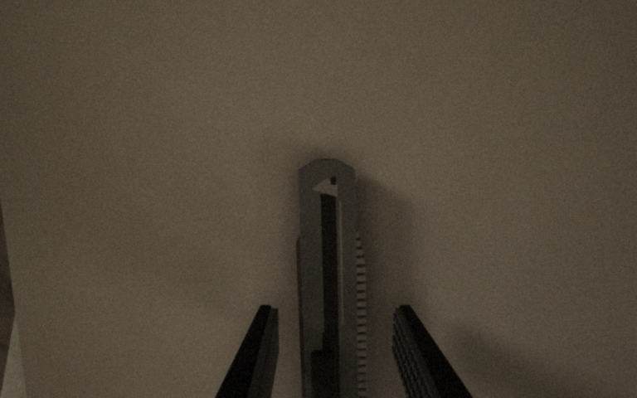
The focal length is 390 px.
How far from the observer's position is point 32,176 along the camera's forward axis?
165 mm

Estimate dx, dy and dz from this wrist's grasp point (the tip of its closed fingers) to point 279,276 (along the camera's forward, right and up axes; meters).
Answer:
(0.011, -0.024, 0.019)

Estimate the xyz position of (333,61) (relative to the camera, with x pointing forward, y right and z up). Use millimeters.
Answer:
(158, 6, 56)

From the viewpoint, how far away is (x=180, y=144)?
163mm

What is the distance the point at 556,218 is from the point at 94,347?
215mm

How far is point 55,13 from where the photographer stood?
0.154m

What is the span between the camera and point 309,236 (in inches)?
6.06

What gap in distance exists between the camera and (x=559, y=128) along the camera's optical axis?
163 millimetres

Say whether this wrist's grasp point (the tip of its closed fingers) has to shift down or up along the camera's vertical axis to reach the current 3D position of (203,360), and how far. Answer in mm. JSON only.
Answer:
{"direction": "down", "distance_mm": 21}

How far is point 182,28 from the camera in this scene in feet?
0.510

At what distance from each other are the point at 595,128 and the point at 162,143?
182 millimetres

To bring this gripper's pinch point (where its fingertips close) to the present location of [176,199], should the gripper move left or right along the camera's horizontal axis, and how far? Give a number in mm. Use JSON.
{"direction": "left", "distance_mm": 68}

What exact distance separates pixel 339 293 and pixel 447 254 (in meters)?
0.052

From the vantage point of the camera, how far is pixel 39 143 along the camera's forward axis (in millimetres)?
163

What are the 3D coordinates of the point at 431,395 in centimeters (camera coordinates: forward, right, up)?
(10.7, 3.1, -5.4)

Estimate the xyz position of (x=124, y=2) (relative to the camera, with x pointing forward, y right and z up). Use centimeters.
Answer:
(15.4, -7.7, 7.8)

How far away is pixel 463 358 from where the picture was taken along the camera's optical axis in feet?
0.591

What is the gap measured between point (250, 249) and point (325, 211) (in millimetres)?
39

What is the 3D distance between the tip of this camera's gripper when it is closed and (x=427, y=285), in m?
0.046

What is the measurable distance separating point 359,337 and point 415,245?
4.6cm

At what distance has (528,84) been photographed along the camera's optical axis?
0.523ft

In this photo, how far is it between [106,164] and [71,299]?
64 millimetres
